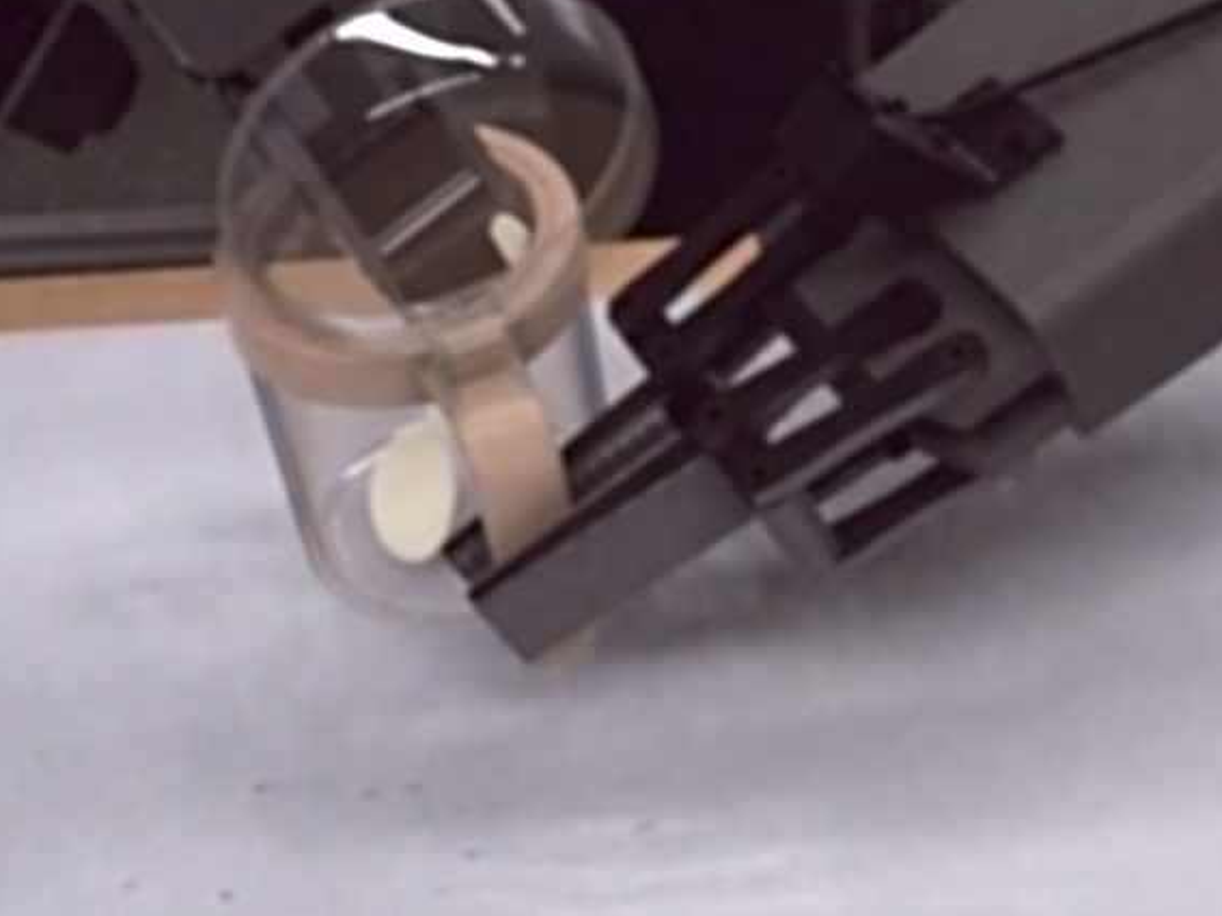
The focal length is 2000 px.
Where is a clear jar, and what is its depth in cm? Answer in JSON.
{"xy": [386, 139], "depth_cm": 32.0}
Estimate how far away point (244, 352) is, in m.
0.425
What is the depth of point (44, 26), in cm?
35.6
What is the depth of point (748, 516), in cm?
41.5
